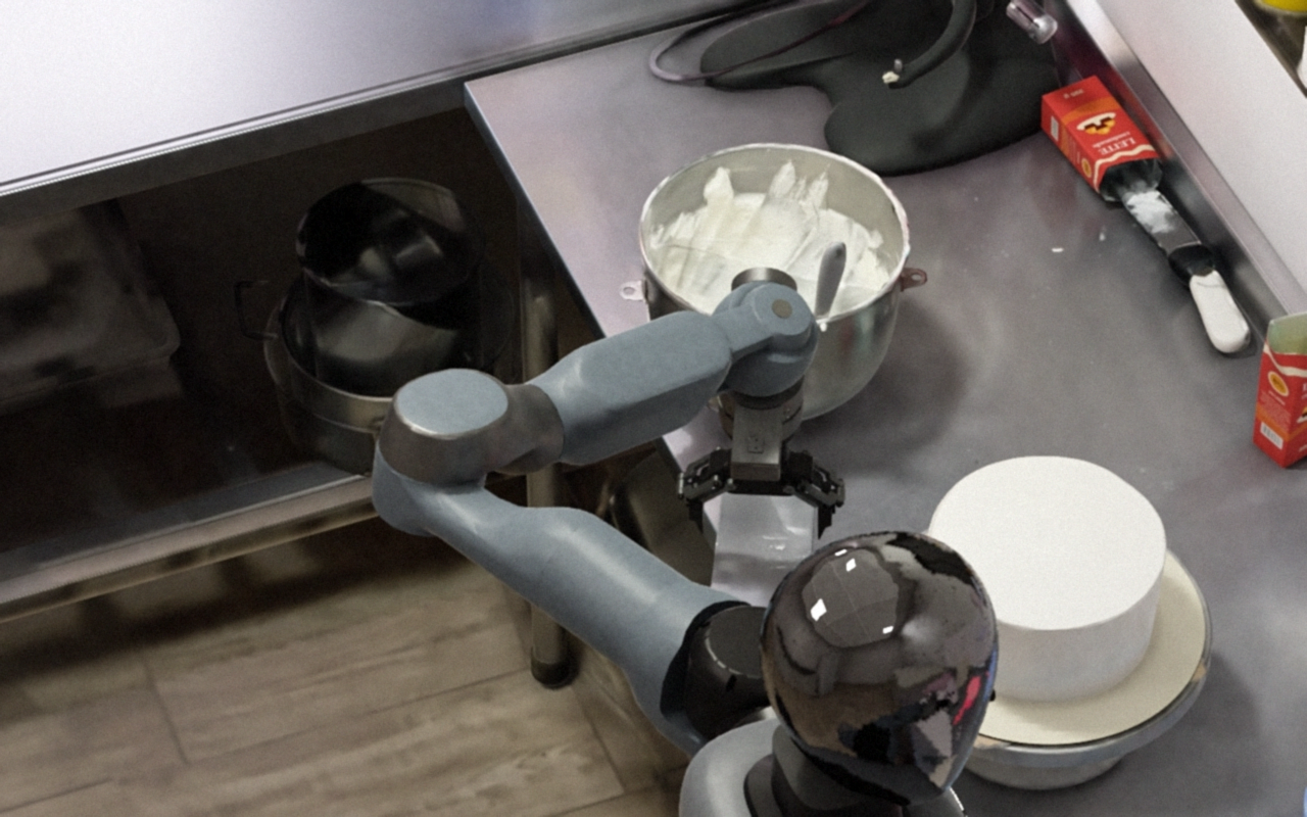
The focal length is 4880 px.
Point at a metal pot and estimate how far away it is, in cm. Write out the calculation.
Location: (394, 349)
Opposite edges: (307, 300), (480, 271)
Apparent size = √((480 − 307)² + (300 − 271)²) = 175 px
Physical size ≈ 19.5 cm
Distance = focal length × physical size ÷ apparent size = 4880 × 19.5 ÷ 175 = 543.8 cm
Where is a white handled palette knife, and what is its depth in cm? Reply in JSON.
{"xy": [1232, 327], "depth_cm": 460.0}
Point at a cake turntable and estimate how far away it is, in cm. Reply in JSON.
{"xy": [1098, 758], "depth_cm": 412.0}
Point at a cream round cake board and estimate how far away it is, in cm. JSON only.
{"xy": [1081, 724], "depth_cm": 412.3}
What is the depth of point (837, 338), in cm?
441.3
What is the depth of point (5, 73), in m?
4.92
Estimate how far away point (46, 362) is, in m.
5.50
